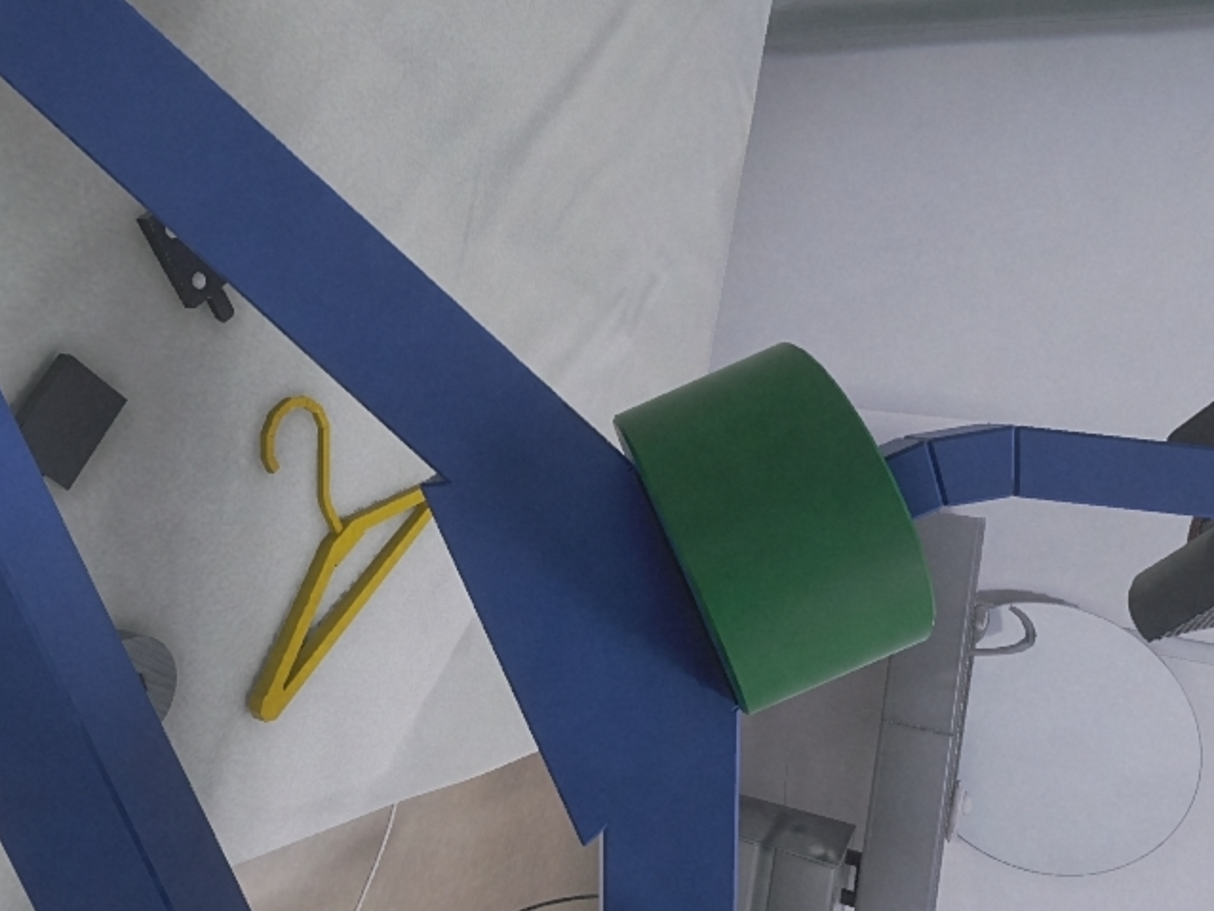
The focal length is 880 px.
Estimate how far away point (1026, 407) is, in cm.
174.4
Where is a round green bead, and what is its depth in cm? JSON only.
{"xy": [807, 567], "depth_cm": 5.4}
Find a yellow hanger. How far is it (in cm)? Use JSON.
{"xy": [267, 708], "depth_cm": 44.4}
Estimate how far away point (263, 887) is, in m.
1.095
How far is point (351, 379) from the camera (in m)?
0.059
